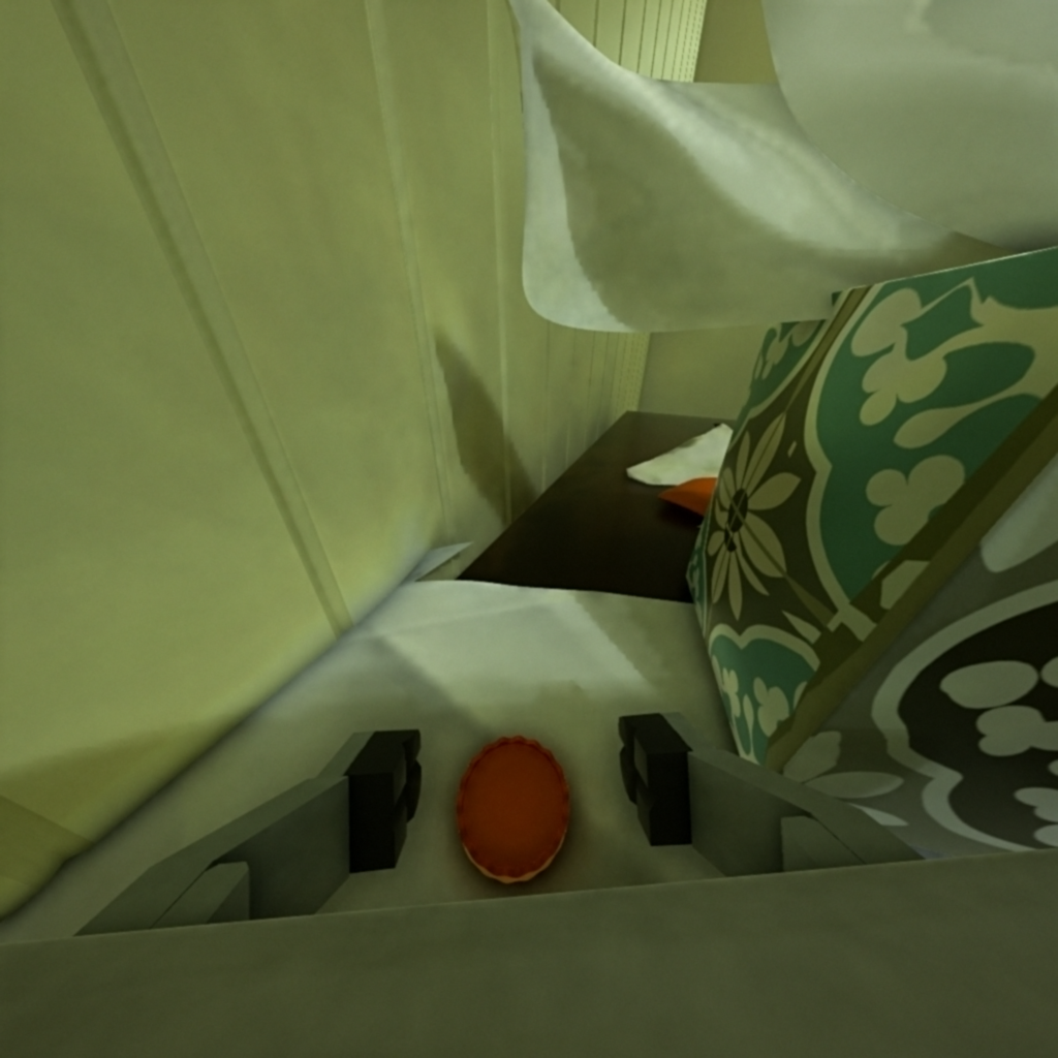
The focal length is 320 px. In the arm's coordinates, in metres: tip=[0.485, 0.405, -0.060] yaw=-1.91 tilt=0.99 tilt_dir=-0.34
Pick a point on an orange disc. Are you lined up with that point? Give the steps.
Orange disc: at (522, 804)
Going straight down, the gripper lands at: (521, 791)
Offset right in the picture ~ 0.000 m
Offset up in the picture ~ -0.002 m
Picture right, in the arm's axes = (cos(yaw), sin(yaw)) = (cos(-1.91), sin(-1.91)) = (-0.333, -0.943)
Picture up, in the arm's axes = (-sin(yaw), cos(yaw)) = (0.943, -0.333)
Move = offset right * picture right + offset up * picture up = 0.000 * (-0.333, -0.943) + (-0.002) * (0.943, -0.333) = (-0.002, 0.001) m
Target = tip + move = (0.485, 0.405) + (-0.002, 0.001) = (0.483, 0.406) m
Length of the move = sqrt((-0.002)**2 + 0.001**2) = 0.002 m
Lined up (within 0.02 m)? 0.002 < 0.02, so yes
